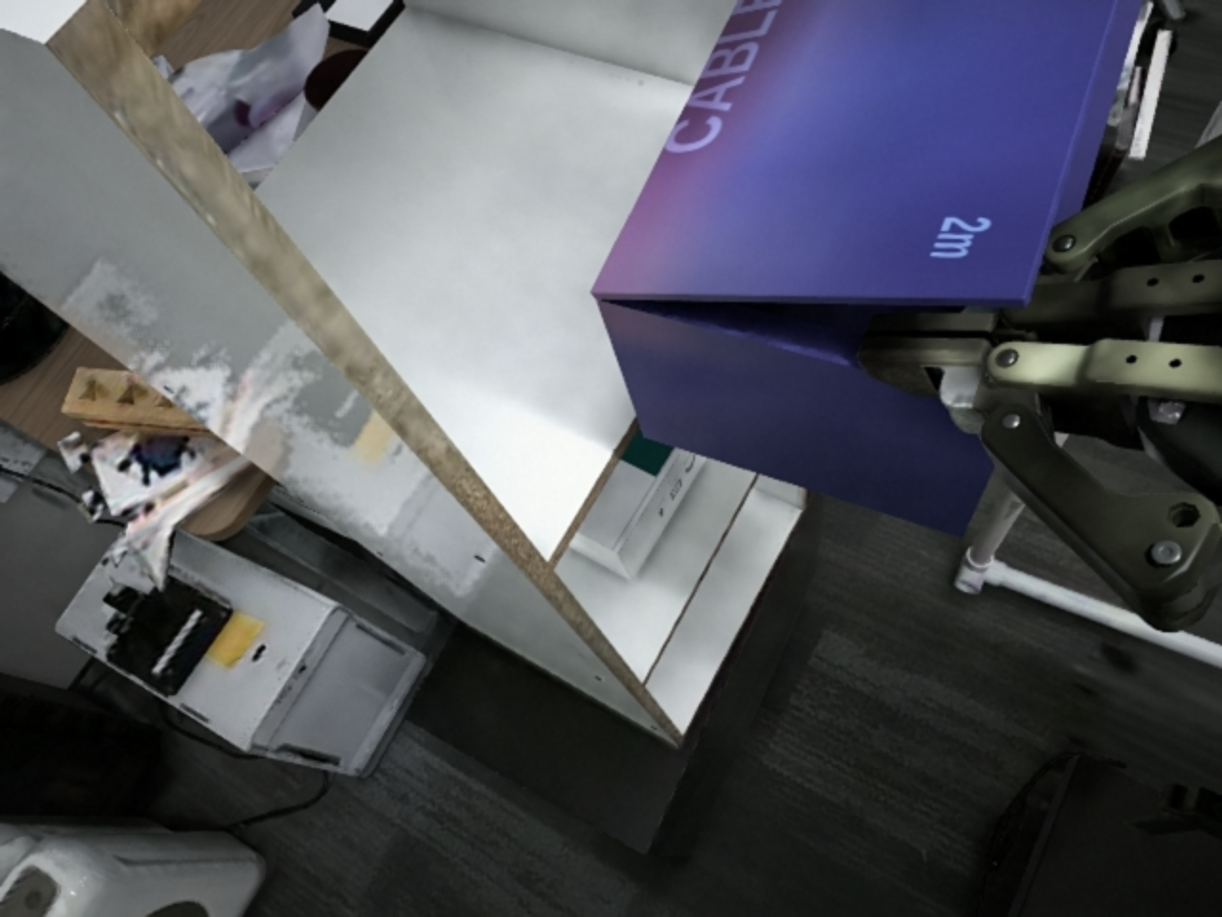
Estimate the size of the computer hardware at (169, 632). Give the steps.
True size: about 15.5 cm
Opposite edges: (105, 594), (204, 654)
Apparent size = sqrt((204 - 105)^2 + (654 - 594)^2) = 116 px
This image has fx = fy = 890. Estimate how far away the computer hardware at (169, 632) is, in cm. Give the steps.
Distance from the camera = focal length * true size / apparent size = 890 * 15.5 / 116 = 118.9 cm
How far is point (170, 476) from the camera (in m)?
0.929
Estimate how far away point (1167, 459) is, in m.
0.202
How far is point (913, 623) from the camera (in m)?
1.438
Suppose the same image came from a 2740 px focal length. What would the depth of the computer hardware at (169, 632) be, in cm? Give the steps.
Distance from the camera = focal length * true size / apparent size = 2740 * 15.5 / 116 = 366.1 cm
